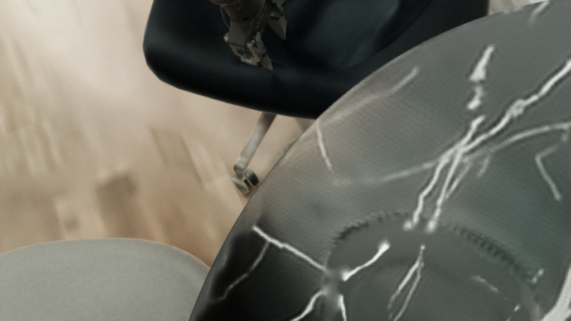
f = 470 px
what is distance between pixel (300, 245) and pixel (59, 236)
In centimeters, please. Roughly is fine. 89 centimetres
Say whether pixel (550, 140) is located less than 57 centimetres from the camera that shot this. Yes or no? yes
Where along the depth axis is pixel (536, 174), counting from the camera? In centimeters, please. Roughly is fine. 37 centimetres
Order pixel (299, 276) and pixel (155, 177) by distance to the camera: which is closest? pixel (299, 276)
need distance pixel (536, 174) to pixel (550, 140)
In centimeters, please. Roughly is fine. 3 centimetres
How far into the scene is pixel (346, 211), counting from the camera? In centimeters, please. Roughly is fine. 36 centimetres
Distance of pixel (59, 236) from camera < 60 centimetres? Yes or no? no
